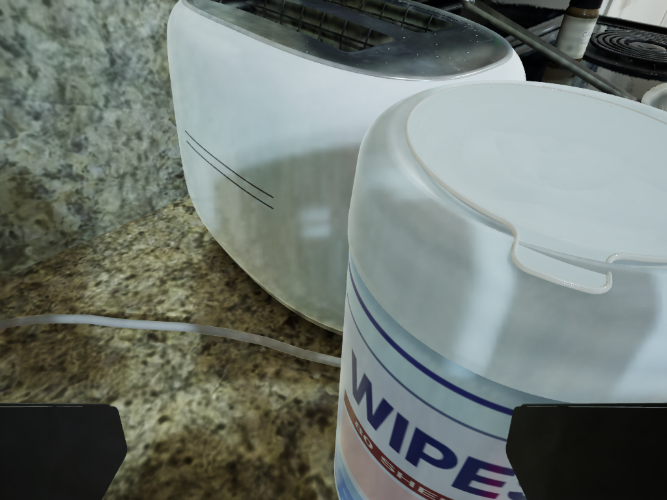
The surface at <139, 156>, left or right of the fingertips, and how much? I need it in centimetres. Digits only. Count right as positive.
-17.9
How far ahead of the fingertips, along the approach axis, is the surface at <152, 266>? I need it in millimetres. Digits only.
277
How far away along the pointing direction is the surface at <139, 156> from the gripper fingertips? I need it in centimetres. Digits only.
33.5
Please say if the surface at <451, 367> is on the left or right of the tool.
right
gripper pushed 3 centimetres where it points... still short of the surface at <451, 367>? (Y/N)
N
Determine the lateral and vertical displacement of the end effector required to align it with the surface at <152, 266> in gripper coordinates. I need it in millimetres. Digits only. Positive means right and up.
(-157, -90)
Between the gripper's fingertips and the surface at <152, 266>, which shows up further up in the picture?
the surface at <152, 266>
